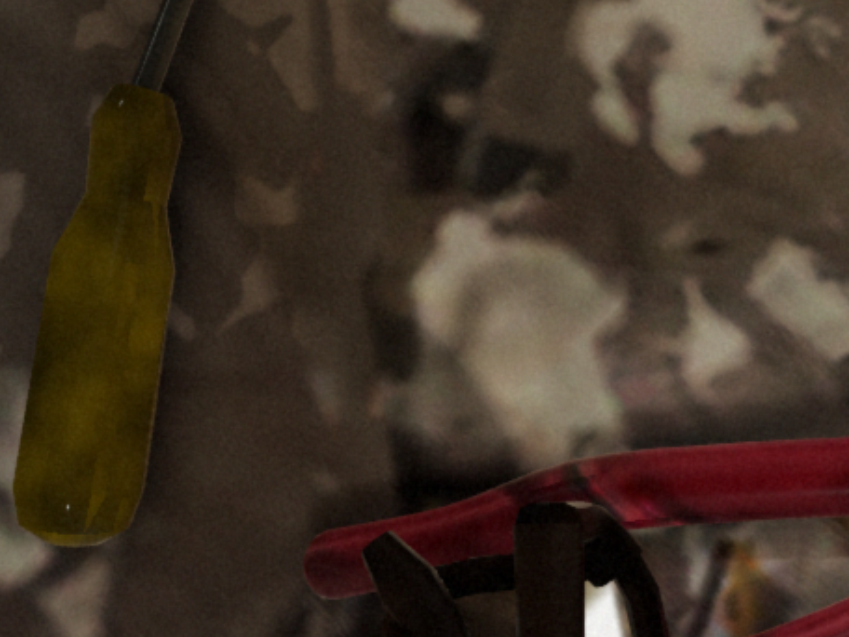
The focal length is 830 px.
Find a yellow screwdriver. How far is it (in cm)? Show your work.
Location: (82, 453)
Opposite edges: (68, 545), (157, 13)
Span in the image = √((157 - 68)² + (545 - 13)²) = 539 px
Actual span ≈ 11.4 cm
Depth = focal length · actual span / span in the image = 830 · 11.4 / 539 = 17.6 cm
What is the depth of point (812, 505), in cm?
15.0
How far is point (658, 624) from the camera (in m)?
0.097
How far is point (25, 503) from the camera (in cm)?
17.0
